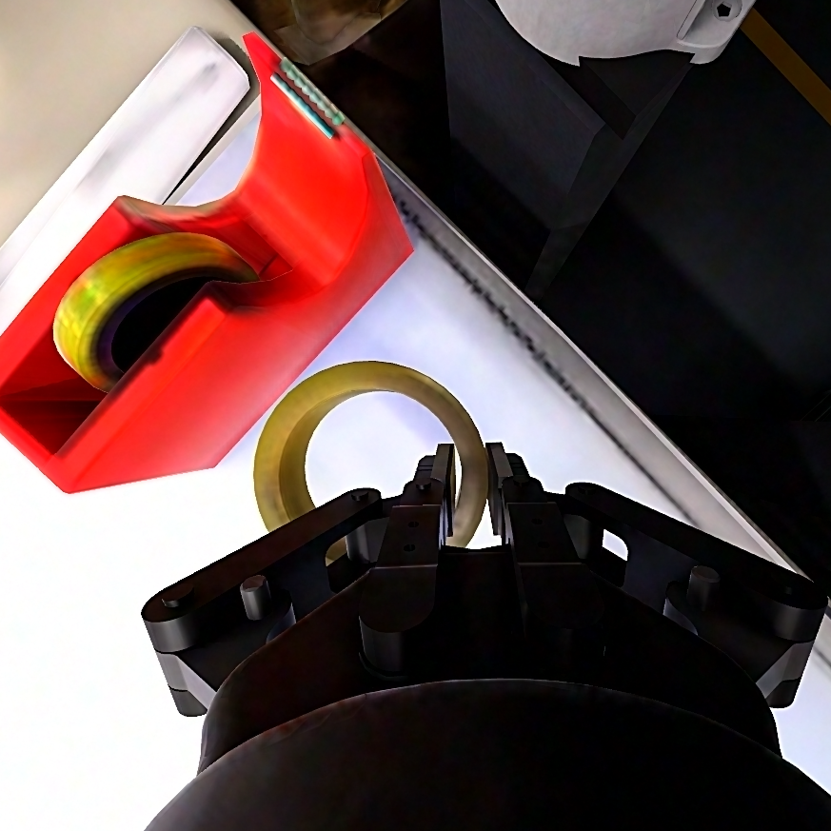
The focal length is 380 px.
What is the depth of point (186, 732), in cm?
27.6
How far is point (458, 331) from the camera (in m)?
0.246
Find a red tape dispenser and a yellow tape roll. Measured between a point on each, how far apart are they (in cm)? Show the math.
Red tape dispenser: at (118, 405), depth ≈ 16.0 cm
Yellow tape roll: at (279, 469), depth ≈ 14.7 cm
Difference in the image plane ≈ 7.8 cm
Depth difference = 16.0 − 14.7 = 1.3 cm
Distance = √(difference in the image plane² + depth difference²) = √(7.8² + 1.3²) = 7.9 cm
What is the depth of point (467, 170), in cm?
41.4
